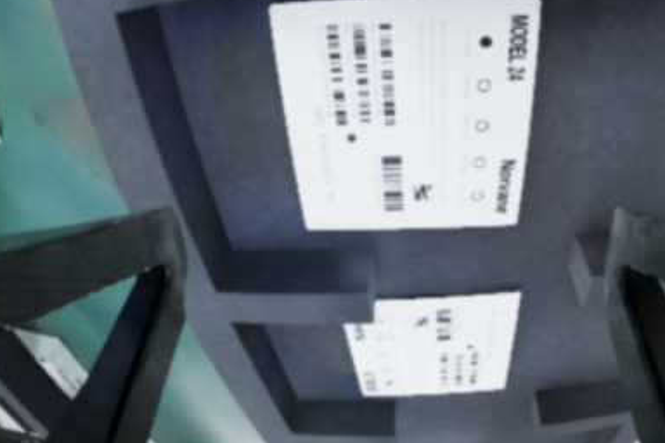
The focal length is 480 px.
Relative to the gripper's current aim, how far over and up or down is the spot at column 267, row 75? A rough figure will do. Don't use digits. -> left four centimetres, up two centimetres
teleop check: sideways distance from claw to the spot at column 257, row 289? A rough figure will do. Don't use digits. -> left five centimetres
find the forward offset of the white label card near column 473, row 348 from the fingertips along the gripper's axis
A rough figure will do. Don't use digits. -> eight centimetres
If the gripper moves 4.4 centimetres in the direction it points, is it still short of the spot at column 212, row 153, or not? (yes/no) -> yes
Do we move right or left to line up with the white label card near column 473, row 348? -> right
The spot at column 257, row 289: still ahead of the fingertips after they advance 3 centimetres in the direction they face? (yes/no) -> yes
